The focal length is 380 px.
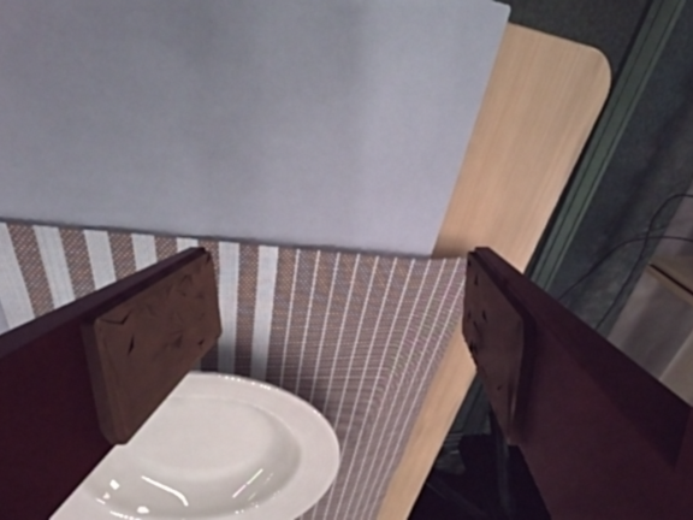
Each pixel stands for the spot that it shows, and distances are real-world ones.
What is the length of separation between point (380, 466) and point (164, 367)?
0.386 metres

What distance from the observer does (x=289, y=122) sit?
20.5 centimetres

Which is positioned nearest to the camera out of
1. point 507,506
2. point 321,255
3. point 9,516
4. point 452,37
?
point 9,516

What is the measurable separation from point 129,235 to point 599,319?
148.3 cm

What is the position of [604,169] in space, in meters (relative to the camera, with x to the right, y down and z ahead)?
(0.684, -0.241, 0.937)

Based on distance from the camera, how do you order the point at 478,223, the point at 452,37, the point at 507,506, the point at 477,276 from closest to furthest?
the point at 477,276 → the point at 452,37 → the point at 478,223 → the point at 507,506

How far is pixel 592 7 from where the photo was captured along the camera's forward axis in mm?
757

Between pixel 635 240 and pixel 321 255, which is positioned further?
pixel 635 240

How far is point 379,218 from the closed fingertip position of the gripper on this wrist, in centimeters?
15.1

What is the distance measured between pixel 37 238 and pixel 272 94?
14.8 cm

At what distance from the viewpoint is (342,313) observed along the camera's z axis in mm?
273

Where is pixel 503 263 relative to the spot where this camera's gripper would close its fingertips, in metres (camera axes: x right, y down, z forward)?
(0.034, -0.008, -0.020)

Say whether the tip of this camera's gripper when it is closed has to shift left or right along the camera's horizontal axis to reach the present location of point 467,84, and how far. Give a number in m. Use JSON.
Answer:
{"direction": "right", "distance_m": 0.068}

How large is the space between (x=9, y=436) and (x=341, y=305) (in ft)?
0.732

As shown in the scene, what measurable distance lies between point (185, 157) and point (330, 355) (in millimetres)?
169

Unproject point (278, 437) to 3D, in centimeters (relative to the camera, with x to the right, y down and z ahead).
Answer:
(-5.4, 14.7, 32.1)

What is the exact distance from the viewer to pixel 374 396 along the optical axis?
12.78 inches

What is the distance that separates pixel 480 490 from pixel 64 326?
1.616 m

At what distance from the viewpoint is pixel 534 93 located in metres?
0.228

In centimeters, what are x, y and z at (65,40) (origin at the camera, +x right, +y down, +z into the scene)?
(-12.1, -9.6, 17.9)

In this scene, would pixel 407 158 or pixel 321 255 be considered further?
pixel 321 255

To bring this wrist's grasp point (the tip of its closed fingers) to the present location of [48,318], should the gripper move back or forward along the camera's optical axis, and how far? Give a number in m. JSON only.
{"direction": "back", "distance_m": 0.037}

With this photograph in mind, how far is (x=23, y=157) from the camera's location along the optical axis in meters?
0.203

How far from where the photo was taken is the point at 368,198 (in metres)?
0.232

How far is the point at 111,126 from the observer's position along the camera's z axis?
199 mm

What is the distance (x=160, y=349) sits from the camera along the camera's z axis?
2.93 inches

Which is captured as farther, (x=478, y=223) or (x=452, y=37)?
(x=478, y=223)
